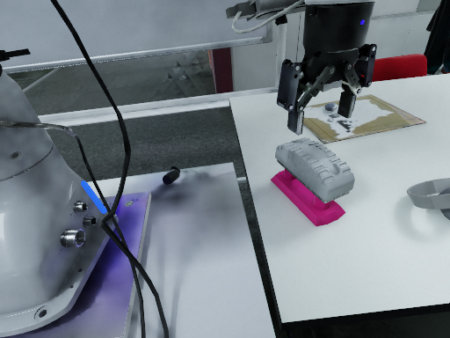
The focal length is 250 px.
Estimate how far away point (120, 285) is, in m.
0.341
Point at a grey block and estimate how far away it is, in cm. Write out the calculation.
Position in the image: (308, 165)
Edge pixels: (288, 141), (347, 193)
Span in the image = √((347 - 288)² + (193 - 141)²) = 79 px
Actual span ≈ 13.0 cm
Distance from the camera = focal length · actual span / span in the image = 250 · 13.0 / 79 = 41.1 cm
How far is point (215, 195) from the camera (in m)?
0.485
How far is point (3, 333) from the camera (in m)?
0.283
